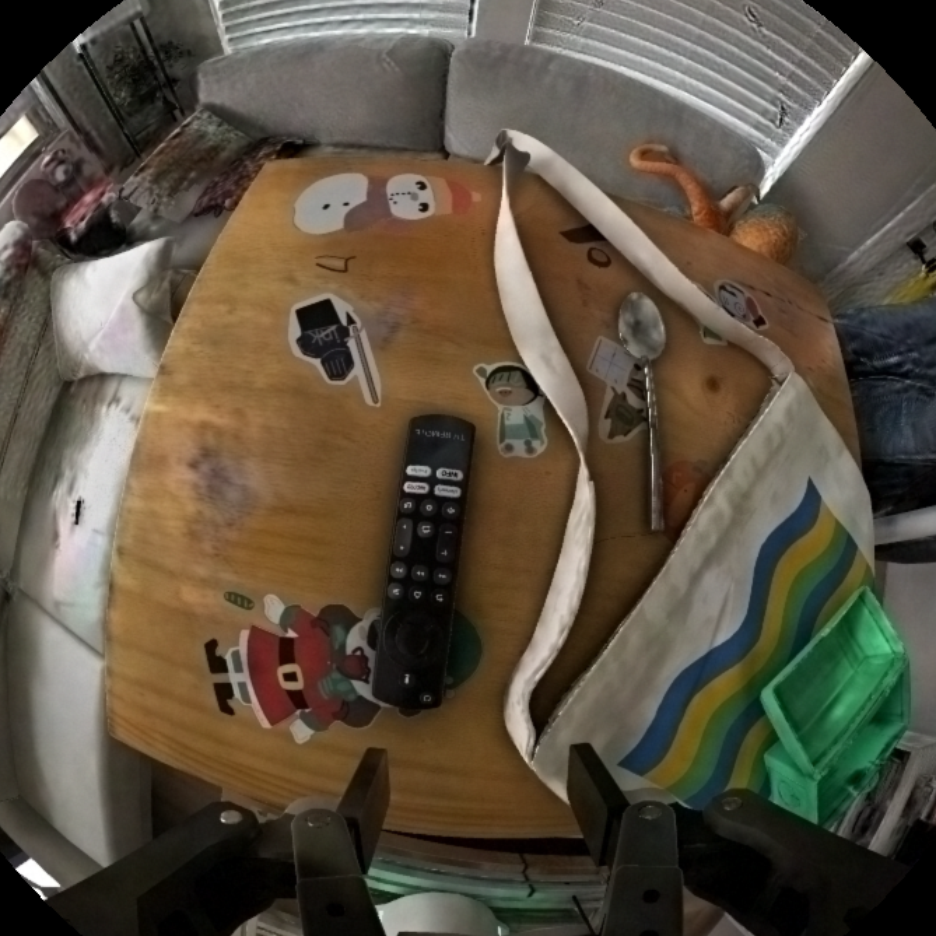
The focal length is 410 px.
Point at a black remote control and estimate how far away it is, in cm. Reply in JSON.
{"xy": [410, 670], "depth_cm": 18.7}
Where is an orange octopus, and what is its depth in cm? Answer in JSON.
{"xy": [767, 223], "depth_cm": 63.3}
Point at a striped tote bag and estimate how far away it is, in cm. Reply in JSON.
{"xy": [750, 598], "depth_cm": 21.8}
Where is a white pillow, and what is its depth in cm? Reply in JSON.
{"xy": [118, 326], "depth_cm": 71.7}
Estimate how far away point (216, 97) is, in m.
0.71
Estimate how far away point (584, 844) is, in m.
0.42
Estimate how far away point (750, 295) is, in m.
0.28
